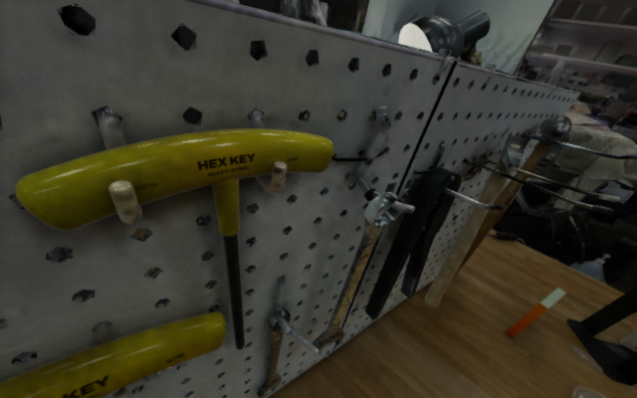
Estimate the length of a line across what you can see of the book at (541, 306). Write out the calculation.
Real span ≈ 12.8 cm
Edges: (508, 335), (562, 290)
Span in the image = √((562 − 508)² + (335 − 290)²) = 70 px
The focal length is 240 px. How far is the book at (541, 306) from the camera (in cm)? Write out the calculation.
Distance = focal length × real span ÷ span in the image = 240 × 12.8 ÷ 70 = 43.9 cm
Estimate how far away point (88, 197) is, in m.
0.07
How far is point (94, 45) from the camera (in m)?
0.07
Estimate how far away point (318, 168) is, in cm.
11.8
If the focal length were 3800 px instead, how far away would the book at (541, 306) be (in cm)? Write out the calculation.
Distance = focal length × real span ÷ span in the image = 3800 × 12.8 ÷ 70 = 694.9 cm
